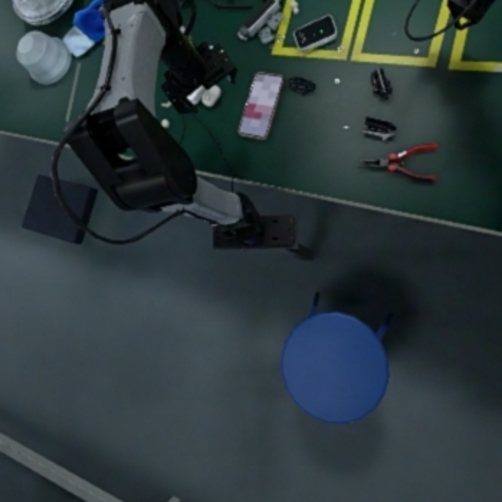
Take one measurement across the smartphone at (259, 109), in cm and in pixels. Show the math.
Real span ≈ 17.3 cm
Edges: (251, 138), (271, 73)
Apparent span = √((271 − 251)² + (138 − 73)²) = 68 px
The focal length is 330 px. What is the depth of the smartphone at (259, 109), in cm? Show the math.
Depth = focal length × real span / apparent span = 330 × 17.3 / 68 = 84.0 cm
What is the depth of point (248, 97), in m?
0.845
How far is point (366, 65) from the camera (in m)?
0.777
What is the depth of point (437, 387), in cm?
129.8
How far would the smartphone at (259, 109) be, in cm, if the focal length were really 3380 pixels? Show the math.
Depth = focal length × real span / apparent span = 3380 × 17.3 / 68 = 859.9 cm
